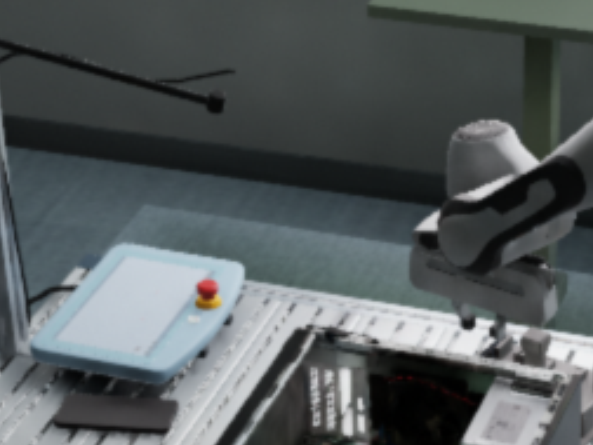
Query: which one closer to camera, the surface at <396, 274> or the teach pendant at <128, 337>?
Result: teach pendant at <128, 337>
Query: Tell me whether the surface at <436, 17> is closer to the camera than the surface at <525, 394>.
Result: no
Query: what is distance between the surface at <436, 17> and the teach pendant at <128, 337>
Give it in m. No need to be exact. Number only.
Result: 1.3
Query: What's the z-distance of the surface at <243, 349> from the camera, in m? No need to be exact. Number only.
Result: 3.0
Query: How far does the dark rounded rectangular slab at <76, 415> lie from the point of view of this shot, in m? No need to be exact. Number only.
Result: 2.9
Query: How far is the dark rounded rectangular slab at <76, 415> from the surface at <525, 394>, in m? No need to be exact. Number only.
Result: 0.6
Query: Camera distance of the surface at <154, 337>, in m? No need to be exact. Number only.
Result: 3.0
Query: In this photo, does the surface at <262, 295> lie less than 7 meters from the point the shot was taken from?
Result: yes
